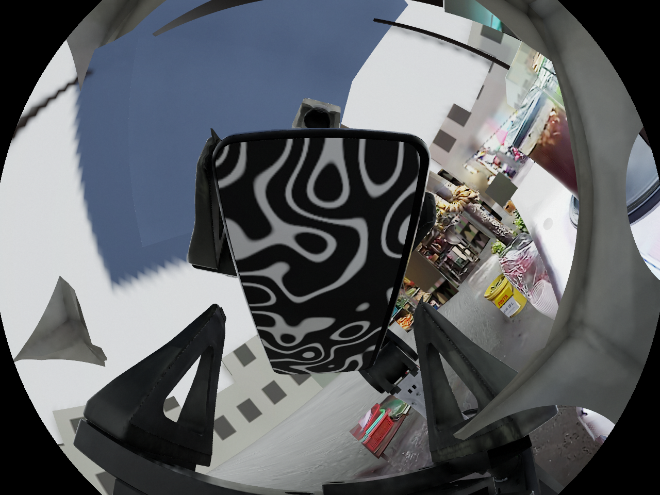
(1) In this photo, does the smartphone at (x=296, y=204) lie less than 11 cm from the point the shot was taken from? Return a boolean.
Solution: True
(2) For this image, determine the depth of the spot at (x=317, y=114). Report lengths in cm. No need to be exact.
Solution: Close to 17 cm.
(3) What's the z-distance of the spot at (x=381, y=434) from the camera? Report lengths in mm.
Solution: 1062 mm or so.
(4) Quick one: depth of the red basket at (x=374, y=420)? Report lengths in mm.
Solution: Looks like 1202 mm.
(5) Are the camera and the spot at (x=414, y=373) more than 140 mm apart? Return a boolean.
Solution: True
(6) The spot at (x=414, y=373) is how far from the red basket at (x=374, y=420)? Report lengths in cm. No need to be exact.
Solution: The distance is about 129 cm.
